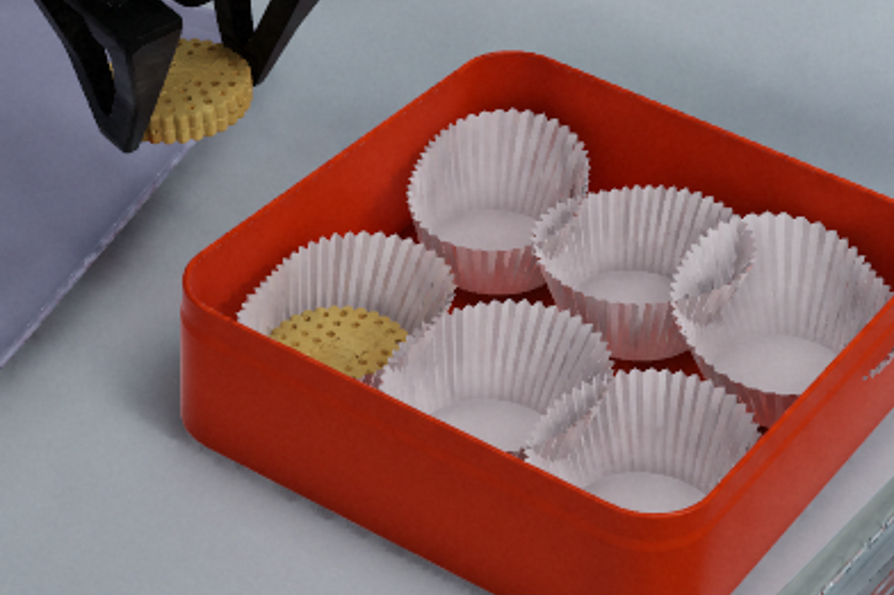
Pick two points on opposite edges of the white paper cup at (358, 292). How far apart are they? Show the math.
Real size ≈ 5.5 cm
Endpoints: (278, 270), (442, 316)
Apparent size = √((442 - 278)² + (316 - 270)²) = 170 px
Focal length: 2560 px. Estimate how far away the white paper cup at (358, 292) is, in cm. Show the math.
Distance = focal length × real size / apparent size = 2560 × 5.5 / 170 = 82.8 cm
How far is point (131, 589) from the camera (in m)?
0.747
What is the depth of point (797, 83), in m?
1.025
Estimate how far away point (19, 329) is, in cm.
83.8
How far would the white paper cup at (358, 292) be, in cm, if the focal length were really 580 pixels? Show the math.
Distance = focal length × real size / apparent size = 580 × 5.5 / 170 = 18.8 cm
